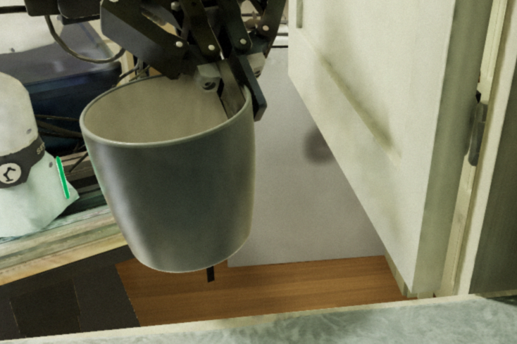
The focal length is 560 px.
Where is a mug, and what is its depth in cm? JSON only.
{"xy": [167, 188], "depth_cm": 30.0}
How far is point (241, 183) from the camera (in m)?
0.328
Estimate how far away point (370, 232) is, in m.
2.219
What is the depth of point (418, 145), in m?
0.338
